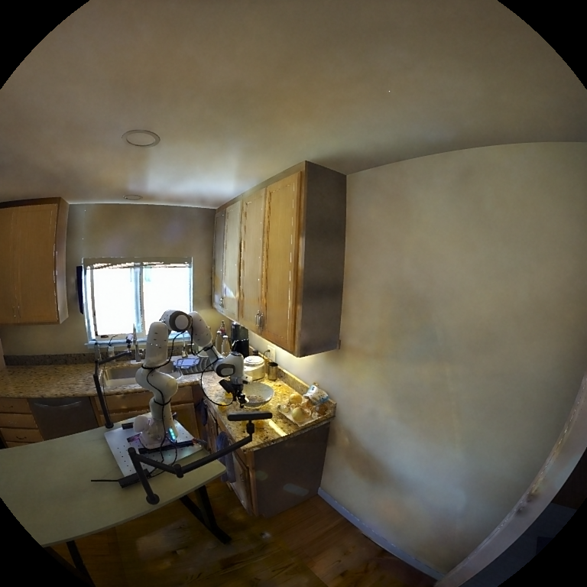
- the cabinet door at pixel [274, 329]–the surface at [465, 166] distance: 131 cm.
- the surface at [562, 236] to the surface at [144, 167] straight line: 198 cm.
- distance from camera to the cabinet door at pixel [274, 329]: 144 cm.
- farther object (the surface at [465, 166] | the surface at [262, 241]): The surface at [262, 241].
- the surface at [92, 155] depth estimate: 81 cm.
